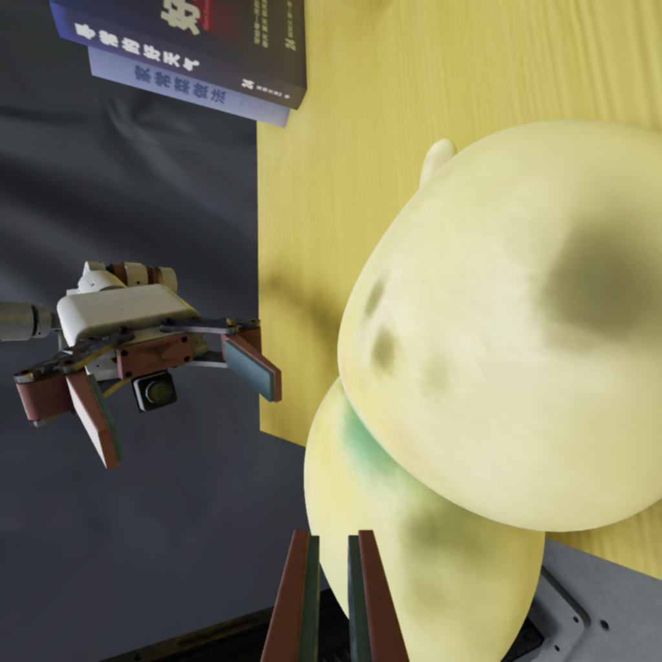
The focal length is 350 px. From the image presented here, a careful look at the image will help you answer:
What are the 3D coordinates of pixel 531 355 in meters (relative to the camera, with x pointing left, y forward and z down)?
(-0.048, 0.085, 0.006)

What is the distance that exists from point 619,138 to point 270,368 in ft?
0.57

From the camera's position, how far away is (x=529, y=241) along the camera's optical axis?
0.288 ft

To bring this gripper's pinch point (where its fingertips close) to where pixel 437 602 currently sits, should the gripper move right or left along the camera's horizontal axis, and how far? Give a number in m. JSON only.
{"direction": "right", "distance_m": 0.035}

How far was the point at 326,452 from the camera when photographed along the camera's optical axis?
0.17m

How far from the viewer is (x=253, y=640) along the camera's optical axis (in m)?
0.41

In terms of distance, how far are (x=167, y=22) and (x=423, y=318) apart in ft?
1.59

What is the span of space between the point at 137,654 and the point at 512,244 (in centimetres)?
51.1

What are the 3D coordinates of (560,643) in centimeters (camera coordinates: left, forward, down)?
(-30.6, 47.0, 41.7)

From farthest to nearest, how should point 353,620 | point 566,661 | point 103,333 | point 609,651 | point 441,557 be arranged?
point 566,661
point 609,651
point 103,333
point 441,557
point 353,620

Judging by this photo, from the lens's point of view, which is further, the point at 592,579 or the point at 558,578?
the point at 558,578

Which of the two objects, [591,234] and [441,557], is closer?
[591,234]

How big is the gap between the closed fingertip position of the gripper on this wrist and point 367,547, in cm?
1.5

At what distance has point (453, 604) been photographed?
0.383ft

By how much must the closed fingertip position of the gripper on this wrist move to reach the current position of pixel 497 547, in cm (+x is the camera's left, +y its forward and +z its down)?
(-5.3, 1.5, 0.2)

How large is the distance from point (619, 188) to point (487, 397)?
57 millimetres

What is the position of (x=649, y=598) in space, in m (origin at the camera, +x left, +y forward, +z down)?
(-0.360, 0.398, 0.303)

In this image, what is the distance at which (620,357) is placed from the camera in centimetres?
7.7

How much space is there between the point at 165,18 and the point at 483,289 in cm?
49.6

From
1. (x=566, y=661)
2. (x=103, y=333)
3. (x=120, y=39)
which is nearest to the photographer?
(x=103, y=333)

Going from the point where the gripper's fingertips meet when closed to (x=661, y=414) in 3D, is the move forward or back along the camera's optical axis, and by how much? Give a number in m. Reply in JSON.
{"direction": "back", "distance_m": 0.023}

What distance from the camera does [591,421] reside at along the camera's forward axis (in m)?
0.08

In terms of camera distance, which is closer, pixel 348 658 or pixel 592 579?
pixel 348 658

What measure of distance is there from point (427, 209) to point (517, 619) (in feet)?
0.47

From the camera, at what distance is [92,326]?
0.760 ft

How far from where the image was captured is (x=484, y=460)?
9.5 cm

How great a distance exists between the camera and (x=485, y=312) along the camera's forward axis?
9.2 cm
